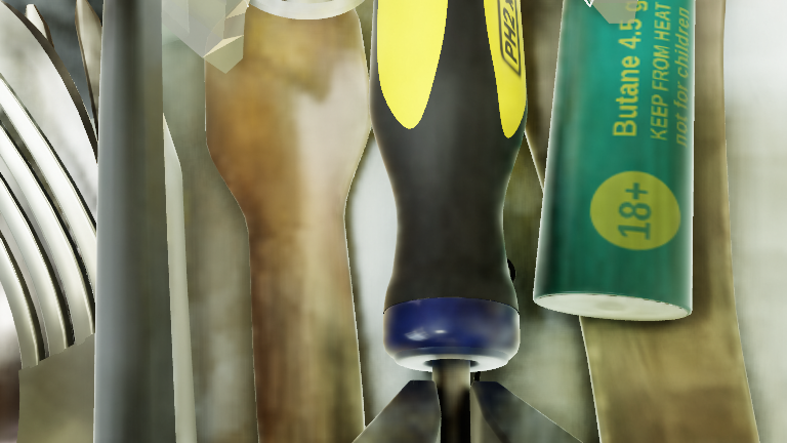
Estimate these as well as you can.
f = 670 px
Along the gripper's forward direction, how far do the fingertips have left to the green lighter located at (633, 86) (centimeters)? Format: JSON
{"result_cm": 2.6}
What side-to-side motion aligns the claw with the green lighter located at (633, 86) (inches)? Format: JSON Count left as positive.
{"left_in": -1.3}
